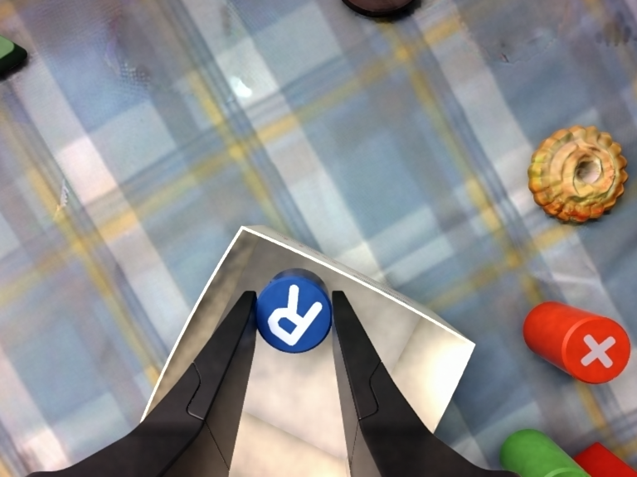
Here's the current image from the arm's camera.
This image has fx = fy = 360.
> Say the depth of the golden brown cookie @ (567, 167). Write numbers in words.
Sixteen centimetres.
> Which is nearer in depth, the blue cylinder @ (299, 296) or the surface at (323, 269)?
The blue cylinder @ (299, 296).
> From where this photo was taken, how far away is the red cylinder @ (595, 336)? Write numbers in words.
Fifteen centimetres.
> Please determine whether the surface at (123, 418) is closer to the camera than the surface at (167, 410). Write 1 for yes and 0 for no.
0
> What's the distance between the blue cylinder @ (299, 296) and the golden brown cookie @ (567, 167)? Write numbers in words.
Fourteen centimetres.
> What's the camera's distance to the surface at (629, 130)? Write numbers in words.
Seventeen centimetres.
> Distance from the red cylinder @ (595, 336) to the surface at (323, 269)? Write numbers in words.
Eleven centimetres.
